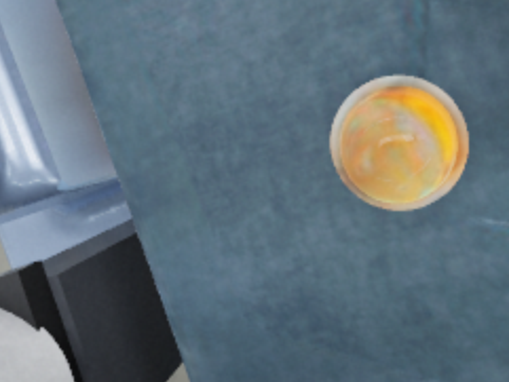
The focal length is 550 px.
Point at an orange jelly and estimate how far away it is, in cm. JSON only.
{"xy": [387, 134], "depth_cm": 31.8}
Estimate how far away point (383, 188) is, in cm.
32.5
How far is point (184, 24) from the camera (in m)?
0.398
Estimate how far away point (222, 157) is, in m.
0.398
